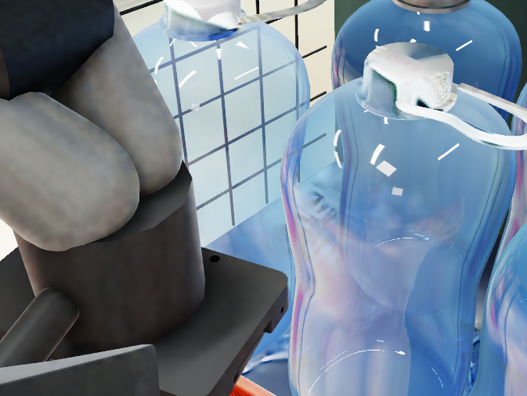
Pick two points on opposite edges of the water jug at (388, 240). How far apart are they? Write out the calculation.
Real size ≈ 12.6 cm
Endpoints: (282, 204), (482, 272)
Size in the image = √((482 − 282)² + (272 − 204)²) = 211 px
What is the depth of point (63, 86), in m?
0.21
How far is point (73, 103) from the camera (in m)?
0.21
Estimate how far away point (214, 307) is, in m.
0.26
